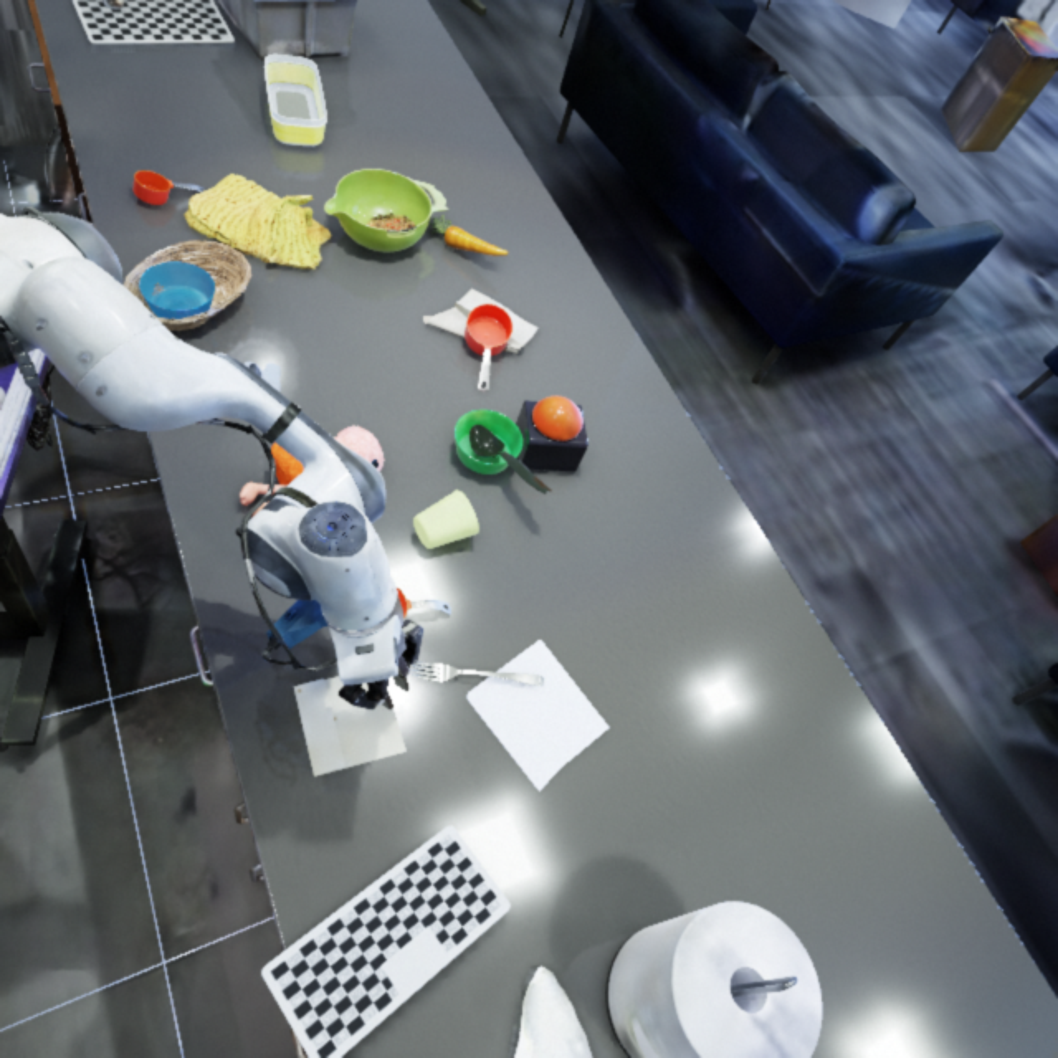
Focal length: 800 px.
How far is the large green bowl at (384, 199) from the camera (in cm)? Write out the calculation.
Real size ≈ 19.6 cm
Edge pixels: (350, 172), (420, 237)
Size in pixels = √((420 − 350)² + (237 − 172)²) = 96 px
Depth = focal length × real size / size in pixels = 800 × 19.6 / 96 = 163.3 cm
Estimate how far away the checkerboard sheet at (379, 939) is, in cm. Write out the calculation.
Real size ≈ 12.9 cm
Edge pixels: (350, 901), (418, 989)
Size in pixels = √((418 − 350)² + (989 − 901)²) = 111 px
Depth = focal length × real size / size in pixels = 800 × 12.9 / 111 = 93.0 cm
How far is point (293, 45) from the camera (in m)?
1.873
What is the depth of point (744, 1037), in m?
0.811
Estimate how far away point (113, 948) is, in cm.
165.4
